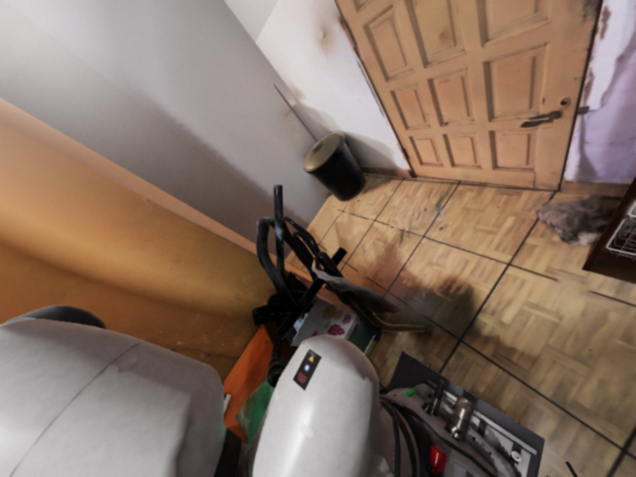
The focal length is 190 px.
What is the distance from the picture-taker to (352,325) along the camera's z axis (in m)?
0.797

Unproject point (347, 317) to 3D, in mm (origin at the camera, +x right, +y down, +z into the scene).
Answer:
(116, 312, 762)

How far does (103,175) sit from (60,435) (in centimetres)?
61.2

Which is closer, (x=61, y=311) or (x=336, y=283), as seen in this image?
(x=61, y=311)

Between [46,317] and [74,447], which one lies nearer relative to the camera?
[74,447]

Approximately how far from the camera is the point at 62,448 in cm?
12.0

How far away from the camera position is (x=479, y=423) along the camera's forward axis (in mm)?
355

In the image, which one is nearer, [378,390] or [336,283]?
[378,390]

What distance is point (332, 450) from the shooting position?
154 millimetres

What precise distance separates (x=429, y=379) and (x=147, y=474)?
49.7 centimetres

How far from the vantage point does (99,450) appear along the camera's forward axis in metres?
0.124

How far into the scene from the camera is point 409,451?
257 millimetres

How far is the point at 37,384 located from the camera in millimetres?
130

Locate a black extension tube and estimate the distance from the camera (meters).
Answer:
[316,283], 0.637 meters

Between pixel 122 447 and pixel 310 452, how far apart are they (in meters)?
0.130

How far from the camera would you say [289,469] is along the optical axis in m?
0.152

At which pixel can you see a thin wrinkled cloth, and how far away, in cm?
(364, 291), 60.1 cm

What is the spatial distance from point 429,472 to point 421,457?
1.6cm

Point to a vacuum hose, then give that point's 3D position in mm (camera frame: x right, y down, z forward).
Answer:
(261,248), at (-182, 31, 620)

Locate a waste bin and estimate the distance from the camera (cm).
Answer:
(321, 164), 165.2 cm

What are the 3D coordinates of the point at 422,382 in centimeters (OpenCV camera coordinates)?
(23.7, 32.6, 43.7)

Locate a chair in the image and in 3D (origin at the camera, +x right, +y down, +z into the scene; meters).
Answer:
(369,330), at (0.206, 0.364, 0.767)
